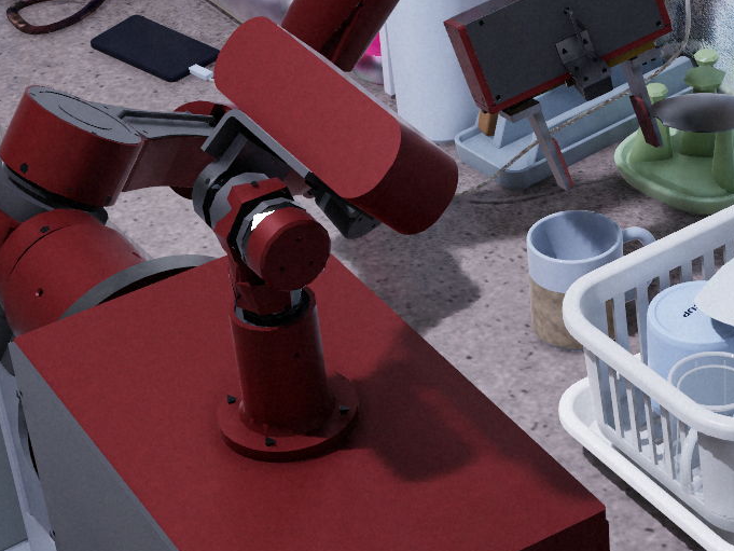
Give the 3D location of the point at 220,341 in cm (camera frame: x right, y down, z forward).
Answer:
(-7.8, 3.5, 113.1)

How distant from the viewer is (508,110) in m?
1.66

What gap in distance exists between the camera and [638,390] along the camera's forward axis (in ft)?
5.39

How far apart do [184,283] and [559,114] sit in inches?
36.87

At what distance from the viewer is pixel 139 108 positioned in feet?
7.18

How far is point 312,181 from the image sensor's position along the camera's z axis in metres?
0.96

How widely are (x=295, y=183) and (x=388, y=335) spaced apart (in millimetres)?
532

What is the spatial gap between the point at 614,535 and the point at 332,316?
515mm

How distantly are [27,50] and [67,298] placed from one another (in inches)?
42.65

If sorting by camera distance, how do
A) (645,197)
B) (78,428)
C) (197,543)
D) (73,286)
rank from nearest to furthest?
1. (197,543)
2. (78,428)
3. (73,286)
4. (645,197)

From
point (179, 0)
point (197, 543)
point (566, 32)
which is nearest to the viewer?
point (197, 543)

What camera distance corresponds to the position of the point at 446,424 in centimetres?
105.4

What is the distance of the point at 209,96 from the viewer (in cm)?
219.5

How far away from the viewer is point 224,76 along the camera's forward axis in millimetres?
1033

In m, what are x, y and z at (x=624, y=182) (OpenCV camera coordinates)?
(0.241, -0.087, 1.983)

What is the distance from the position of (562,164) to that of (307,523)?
28.20 inches

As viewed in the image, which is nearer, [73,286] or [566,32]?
[73,286]

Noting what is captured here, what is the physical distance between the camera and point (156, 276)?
1.21m

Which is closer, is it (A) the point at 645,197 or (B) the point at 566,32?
(B) the point at 566,32

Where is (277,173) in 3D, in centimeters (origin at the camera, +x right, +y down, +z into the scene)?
(-4.3, -4.9, 102.7)

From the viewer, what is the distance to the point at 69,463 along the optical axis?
1.12m

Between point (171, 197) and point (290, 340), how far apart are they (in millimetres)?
1034
